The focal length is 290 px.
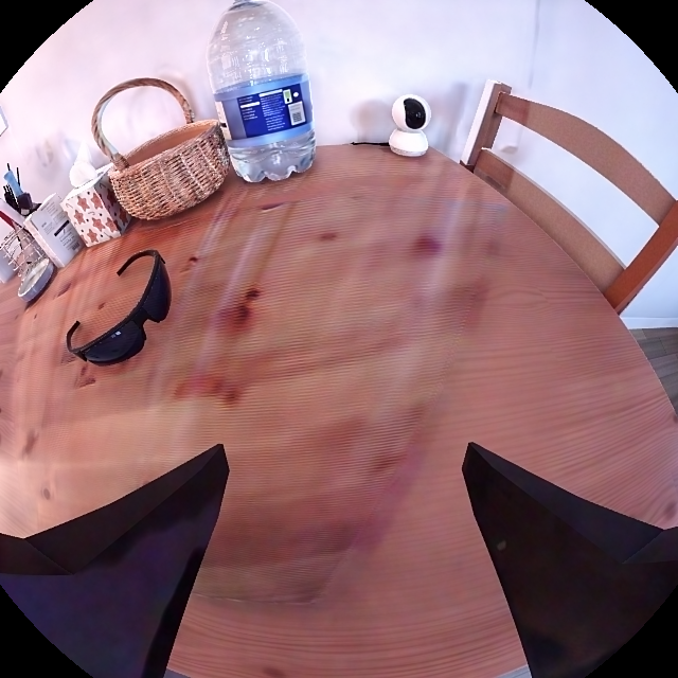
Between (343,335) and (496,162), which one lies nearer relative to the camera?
(343,335)

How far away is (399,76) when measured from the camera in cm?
37.1

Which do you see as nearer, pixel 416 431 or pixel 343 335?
pixel 416 431

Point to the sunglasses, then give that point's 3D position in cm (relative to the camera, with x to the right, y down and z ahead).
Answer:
(126, 338), at (-19.7, 0.0, 21.7)

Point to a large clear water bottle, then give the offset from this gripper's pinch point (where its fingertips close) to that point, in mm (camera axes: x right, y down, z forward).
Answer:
[257,30], offset (-104, -423, 124)

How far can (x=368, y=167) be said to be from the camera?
41.9cm

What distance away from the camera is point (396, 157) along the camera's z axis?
0.446 metres

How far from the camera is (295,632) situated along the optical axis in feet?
0.387

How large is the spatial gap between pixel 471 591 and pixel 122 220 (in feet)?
2.123

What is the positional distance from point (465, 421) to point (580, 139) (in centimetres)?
43.0

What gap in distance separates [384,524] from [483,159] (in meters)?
0.588

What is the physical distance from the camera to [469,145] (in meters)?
0.427

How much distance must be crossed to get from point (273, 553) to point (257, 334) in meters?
0.178

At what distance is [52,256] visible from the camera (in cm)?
33.1

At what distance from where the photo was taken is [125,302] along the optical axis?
28.3 cm

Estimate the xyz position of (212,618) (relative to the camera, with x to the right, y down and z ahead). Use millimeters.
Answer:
(-89, 196, 120)

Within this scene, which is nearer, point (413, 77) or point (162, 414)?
point (162, 414)

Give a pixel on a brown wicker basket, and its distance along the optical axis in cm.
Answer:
(149,174), 29.5 cm

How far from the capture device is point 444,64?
0.336 m

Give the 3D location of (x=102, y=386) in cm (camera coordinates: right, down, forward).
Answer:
(-24.2, 4.8, 22.3)
